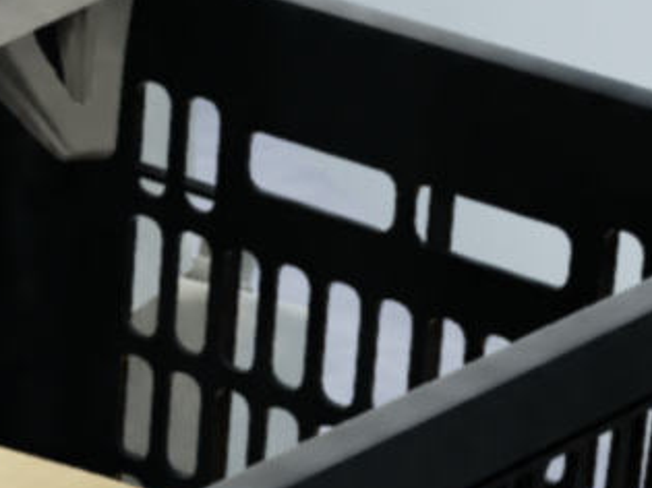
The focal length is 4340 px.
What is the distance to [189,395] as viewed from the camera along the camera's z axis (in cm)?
201.0

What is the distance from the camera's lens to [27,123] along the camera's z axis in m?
1.230

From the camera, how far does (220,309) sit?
1.349 meters

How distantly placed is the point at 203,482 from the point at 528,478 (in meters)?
0.290

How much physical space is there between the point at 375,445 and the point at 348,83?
12.02 inches

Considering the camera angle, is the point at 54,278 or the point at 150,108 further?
the point at 150,108

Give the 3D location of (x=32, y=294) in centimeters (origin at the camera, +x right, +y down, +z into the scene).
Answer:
(-9.4, 1.6, 139.3)

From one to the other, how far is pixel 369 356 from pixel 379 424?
30.1 cm

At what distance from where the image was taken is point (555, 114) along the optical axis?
125.1 centimetres

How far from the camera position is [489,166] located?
4.169 feet

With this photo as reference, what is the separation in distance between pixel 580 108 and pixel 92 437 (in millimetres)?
234

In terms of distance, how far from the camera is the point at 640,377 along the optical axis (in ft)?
3.588

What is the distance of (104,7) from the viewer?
124.7cm

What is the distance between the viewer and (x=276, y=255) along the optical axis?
4.363ft

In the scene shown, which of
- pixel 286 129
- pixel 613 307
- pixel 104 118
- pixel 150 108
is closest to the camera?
pixel 613 307

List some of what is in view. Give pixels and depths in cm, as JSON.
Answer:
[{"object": "black plastic crate", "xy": [261, 44], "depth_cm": 131.5}]

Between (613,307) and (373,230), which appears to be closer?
(613,307)

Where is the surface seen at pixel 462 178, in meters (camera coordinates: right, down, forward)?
(0.040, -0.019, 1.278)
